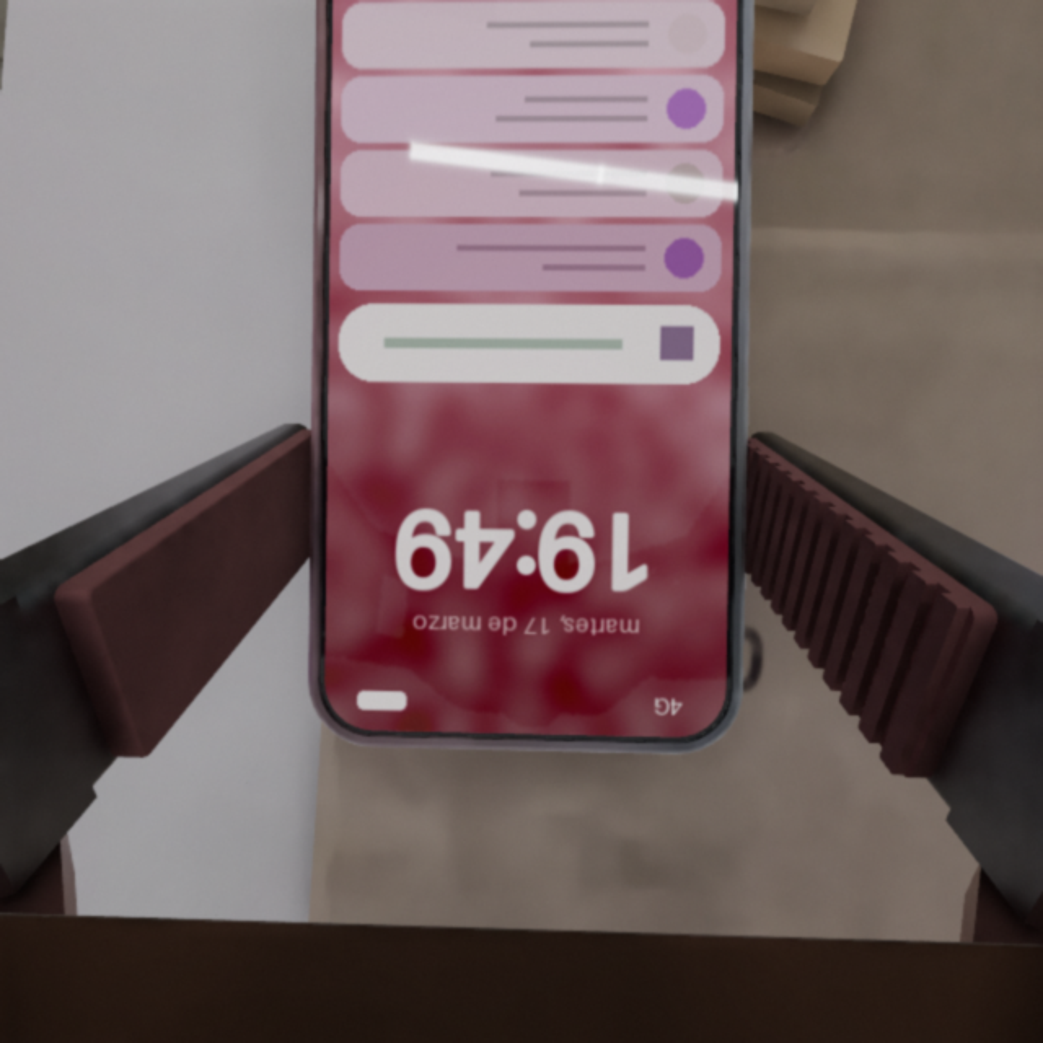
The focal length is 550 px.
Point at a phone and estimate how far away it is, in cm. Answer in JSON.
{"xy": [499, 170], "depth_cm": 9.3}
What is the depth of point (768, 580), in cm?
8.3
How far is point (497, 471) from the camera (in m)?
0.093
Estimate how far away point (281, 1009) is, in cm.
1.9
